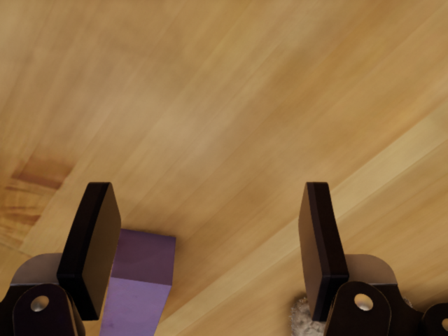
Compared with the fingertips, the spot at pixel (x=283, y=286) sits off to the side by 50 mm to the right.
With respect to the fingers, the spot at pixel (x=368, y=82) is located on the right.
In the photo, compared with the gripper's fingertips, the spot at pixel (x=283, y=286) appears lower.
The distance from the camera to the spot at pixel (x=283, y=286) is 322 mm.
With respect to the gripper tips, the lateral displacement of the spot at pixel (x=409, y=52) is 90 mm to the right.
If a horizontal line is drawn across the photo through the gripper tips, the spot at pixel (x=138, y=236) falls below it.
